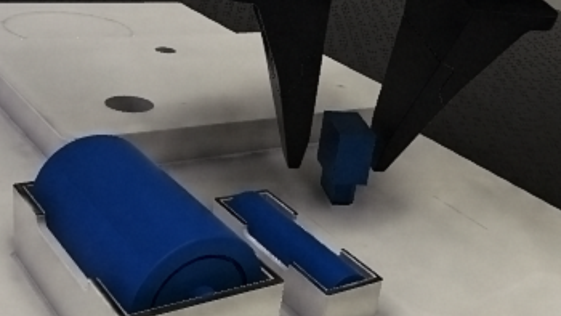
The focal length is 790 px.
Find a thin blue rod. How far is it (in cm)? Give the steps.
Pixel: (276, 238)
Edges: (280, 261), (304, 230)
Span in the image = sqrt((304 - 280)**2 + (261 - 230)**2) = 39 px
True span ~ 1.1 cm
Distance = focal length * true span / span in the image = 790 * 1.1 / 39 = 22.3 cm
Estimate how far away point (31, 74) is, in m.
0.29
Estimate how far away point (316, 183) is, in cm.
27.6
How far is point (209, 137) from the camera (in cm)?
27.6
